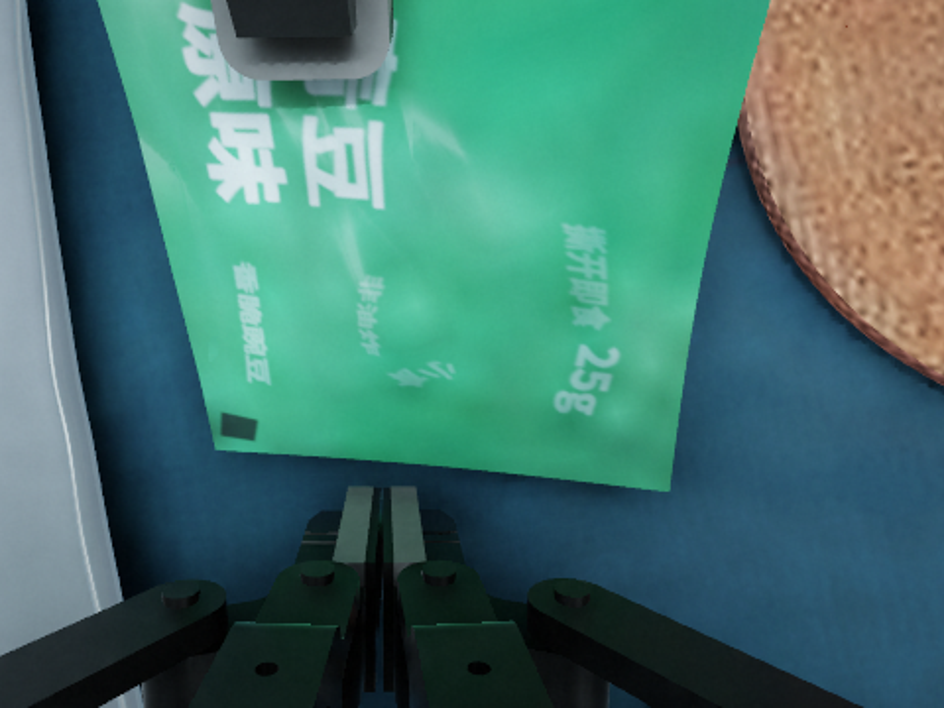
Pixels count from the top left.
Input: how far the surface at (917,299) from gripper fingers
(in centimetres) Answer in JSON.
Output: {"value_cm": 11}
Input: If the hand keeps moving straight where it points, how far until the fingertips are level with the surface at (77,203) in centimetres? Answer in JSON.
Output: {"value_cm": 3}
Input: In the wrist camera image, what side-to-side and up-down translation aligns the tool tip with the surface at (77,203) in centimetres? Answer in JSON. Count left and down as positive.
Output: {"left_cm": 7, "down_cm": -7}
